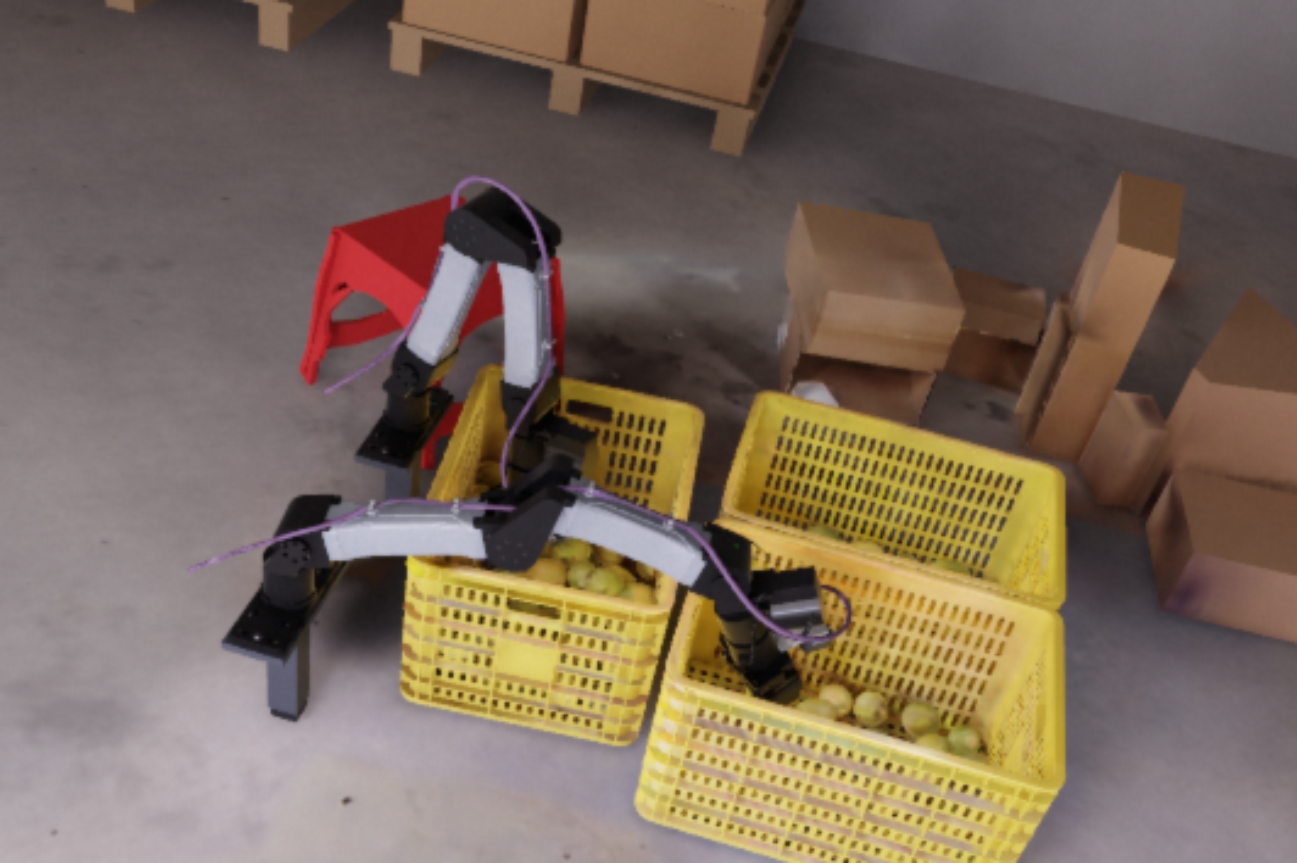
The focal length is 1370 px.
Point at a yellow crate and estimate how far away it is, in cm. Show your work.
Position in the image: (1032, 569)
Endpoints: (736, 450), (1065, 540)
Apparent span = √((1065 − 736)² + (540 − 450)²) = 341 px
Actual span ≈ 49.2 cm
Distance = focal length × actual span / apparent span = 1370 × 49.2 / 341 = 197.7 cm
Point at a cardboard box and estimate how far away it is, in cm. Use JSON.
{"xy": [1264, 437], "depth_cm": 239.4}
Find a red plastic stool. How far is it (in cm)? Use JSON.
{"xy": [405, 242], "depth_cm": 225.9}
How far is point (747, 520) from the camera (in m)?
1.890
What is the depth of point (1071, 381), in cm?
252.0
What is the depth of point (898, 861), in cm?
174.8
